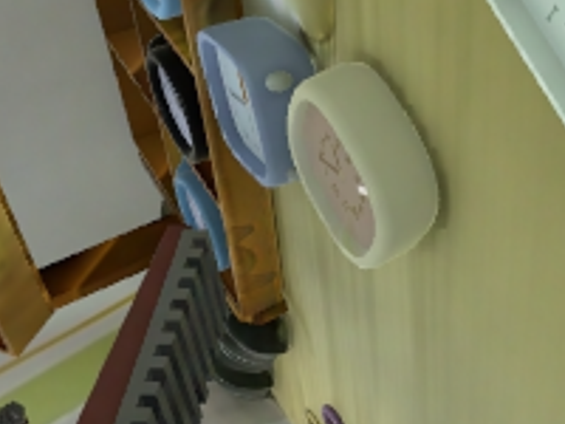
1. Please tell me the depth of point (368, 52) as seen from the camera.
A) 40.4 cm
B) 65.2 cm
A
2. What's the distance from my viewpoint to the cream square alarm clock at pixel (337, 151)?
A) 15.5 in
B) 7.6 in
A
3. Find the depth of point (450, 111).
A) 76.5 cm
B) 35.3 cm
B
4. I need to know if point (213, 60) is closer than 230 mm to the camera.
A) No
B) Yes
A
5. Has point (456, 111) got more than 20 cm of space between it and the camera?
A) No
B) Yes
B
